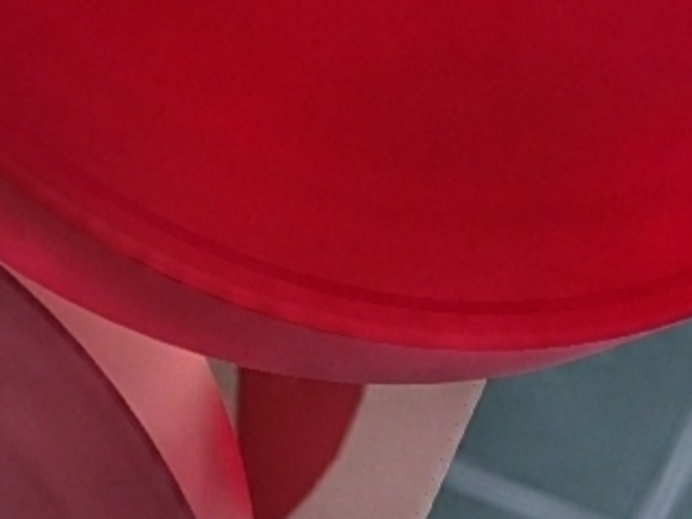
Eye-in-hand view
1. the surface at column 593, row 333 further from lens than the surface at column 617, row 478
Nope.
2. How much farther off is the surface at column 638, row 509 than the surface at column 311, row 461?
Approx. 5 centimetres.
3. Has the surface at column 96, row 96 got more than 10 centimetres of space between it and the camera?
Yep.
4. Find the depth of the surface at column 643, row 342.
Approx. 25 centimetres.
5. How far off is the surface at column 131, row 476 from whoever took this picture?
Approx. 15 centimetres.
